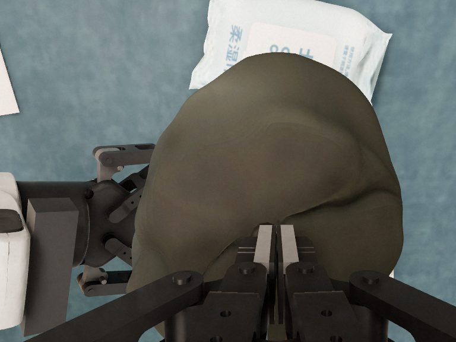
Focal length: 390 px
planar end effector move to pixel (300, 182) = 11 millimetres to the right; 20 millimetres up
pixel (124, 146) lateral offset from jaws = 137 millimetres to the left
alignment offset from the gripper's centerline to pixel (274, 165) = 1 millimetre to the left; 28 millimetres up
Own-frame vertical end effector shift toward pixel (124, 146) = Up
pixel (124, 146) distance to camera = 350 millimetres
